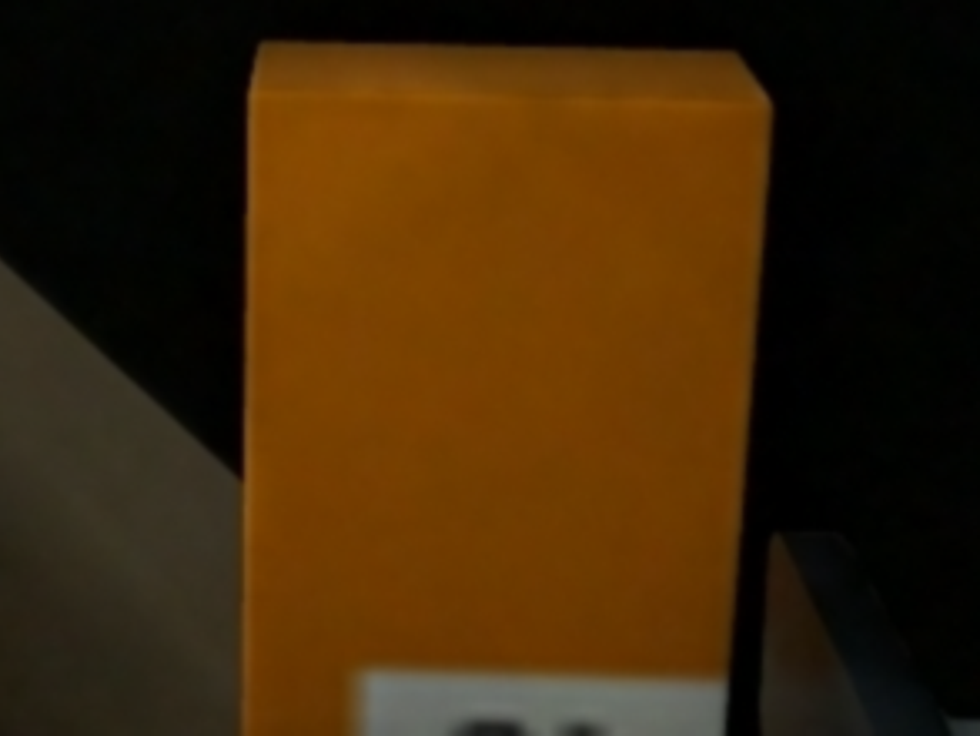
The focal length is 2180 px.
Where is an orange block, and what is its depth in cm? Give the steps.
Position in the image: (570, 306)
Edges: (244, 387), (752, 394)
Size in the image = √((752 − 244)² + (394 − 387)²) = 508 px
Physical size ≈ 5.2 cm
Depth = focal length × physical size / size in the image = 2180 × 5.2 / 508 = 22.3 cm
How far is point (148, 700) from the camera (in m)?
0.721
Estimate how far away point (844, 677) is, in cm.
16.6
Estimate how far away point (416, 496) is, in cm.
22.7
